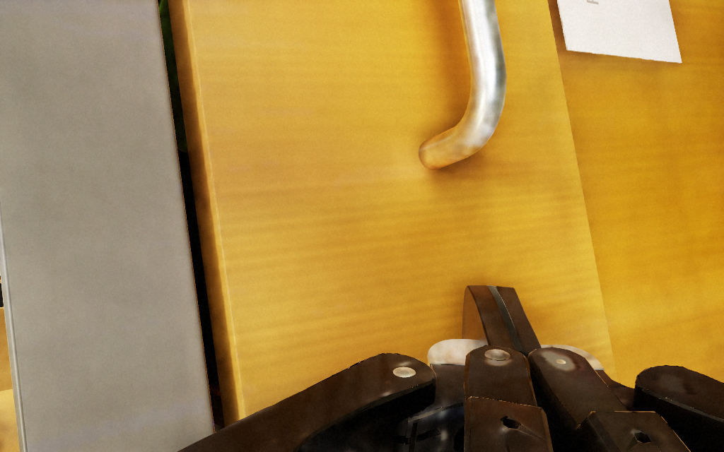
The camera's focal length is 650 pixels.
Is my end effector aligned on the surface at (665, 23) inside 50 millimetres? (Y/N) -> N
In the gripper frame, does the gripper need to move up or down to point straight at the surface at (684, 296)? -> down
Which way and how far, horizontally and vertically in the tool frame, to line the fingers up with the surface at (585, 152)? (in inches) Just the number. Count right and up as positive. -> +1.9, +1.2
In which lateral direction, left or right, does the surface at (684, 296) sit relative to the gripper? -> right
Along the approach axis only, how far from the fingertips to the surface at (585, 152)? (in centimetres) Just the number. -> 8.5
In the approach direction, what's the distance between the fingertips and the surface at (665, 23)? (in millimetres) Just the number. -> 130
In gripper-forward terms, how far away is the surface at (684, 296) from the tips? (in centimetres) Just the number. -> 8.4
